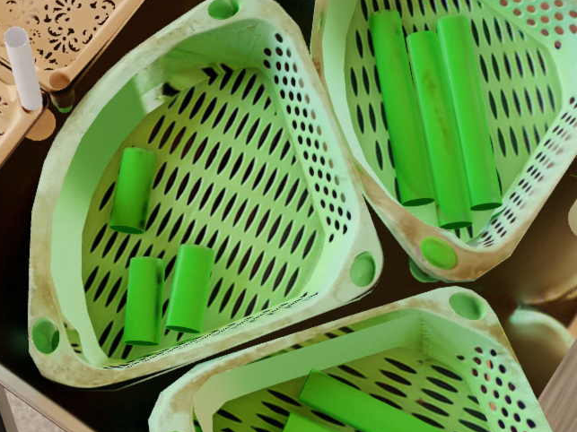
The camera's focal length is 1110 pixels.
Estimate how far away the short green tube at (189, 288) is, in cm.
97.3
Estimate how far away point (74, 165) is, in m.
0.966
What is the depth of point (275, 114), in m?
1.043
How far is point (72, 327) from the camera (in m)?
0.915
